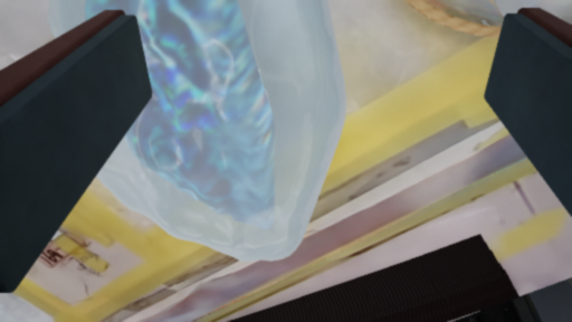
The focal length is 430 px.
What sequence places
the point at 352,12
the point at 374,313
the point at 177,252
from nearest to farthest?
the point at 352,12
the point at 177,252
the point at 374,313

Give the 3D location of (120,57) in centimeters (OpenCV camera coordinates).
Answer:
(-3.3, -2.1, 8.6)

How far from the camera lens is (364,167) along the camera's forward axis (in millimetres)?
242

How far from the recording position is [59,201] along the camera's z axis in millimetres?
66

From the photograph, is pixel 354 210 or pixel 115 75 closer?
pixel 115 75

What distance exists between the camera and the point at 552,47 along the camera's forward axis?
0.236 feet

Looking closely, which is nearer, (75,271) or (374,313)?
(75,271)

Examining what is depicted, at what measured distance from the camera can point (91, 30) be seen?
82 mm

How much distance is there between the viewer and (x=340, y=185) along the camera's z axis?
0.25 meters

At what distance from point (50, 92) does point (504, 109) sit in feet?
0.27

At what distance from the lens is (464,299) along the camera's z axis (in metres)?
0.32

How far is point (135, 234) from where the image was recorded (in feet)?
0.93

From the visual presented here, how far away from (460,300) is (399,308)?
44 mm

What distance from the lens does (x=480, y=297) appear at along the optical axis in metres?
0.31

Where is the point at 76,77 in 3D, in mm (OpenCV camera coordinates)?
(-34, -13, 70)

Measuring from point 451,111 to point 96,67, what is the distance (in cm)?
18.5

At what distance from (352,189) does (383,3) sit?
0.346 feet
